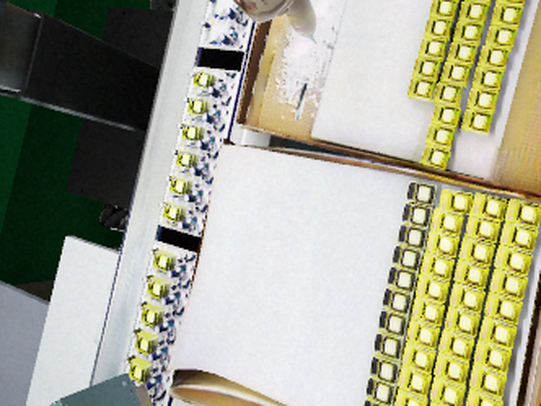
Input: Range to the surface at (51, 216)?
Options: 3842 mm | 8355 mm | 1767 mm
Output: 1767 mm
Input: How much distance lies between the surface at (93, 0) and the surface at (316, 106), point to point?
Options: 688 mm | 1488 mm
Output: 1488 mm
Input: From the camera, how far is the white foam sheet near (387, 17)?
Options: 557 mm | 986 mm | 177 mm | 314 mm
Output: 557 mm
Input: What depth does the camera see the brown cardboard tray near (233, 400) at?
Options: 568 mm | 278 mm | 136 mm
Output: 568 mm
